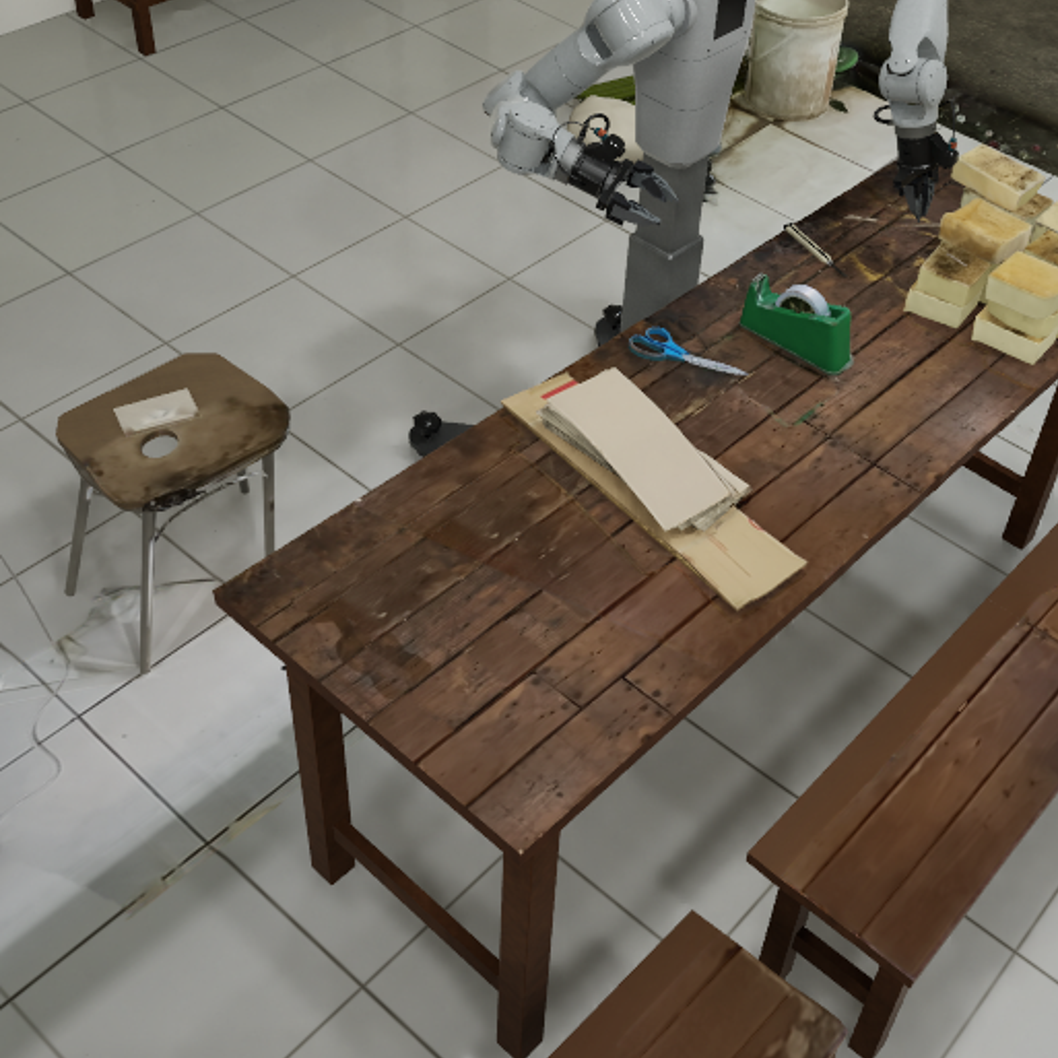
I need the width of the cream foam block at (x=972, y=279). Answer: 0.12 metres
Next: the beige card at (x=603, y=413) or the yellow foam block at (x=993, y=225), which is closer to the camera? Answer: the beige card
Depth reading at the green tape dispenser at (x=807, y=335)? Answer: 2.50 metres
